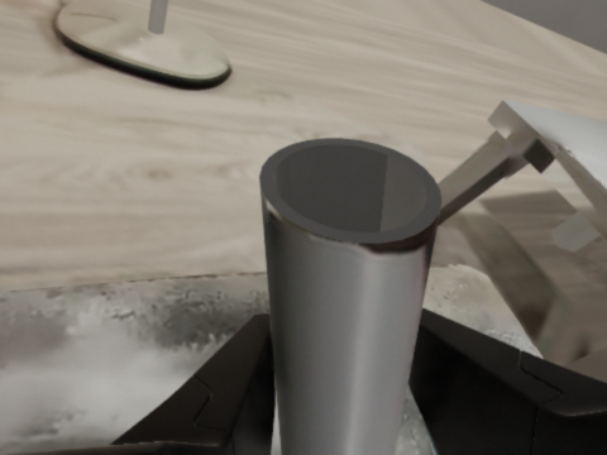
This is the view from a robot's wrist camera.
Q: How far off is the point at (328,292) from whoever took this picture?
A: 73 millimetres.
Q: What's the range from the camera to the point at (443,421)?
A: 85 millimetres.
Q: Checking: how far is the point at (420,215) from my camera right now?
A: 71 millimetres.
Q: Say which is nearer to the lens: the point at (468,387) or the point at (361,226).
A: The point at (468,387).
